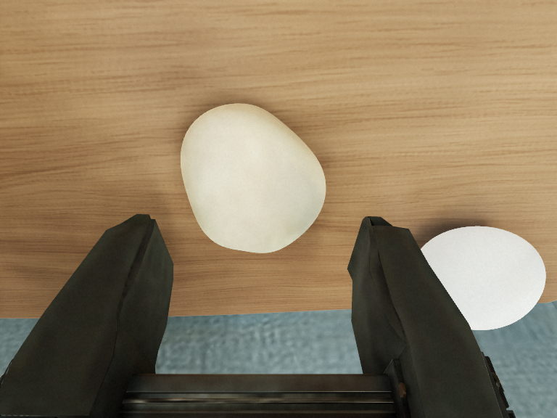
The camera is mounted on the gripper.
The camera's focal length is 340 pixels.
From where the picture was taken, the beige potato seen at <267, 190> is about 3 inches away.
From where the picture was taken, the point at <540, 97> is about 4 inches away.
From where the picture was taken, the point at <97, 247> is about 3 inches away.
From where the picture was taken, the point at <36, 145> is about 5 inches away.
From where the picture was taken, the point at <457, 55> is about 4 inches away.
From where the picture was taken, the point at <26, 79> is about 4 inches away.
